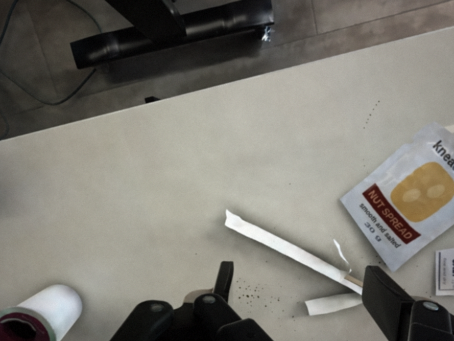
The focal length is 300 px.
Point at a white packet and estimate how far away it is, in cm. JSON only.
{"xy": [431, 193], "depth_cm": 21.8}
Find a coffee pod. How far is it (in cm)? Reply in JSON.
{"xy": [53, 307], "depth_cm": 22.5}
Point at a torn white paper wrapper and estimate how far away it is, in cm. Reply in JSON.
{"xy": [317, 303], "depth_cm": 24.1}
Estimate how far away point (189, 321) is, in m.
0.108
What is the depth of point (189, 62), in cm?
102.8
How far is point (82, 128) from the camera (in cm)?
22.8
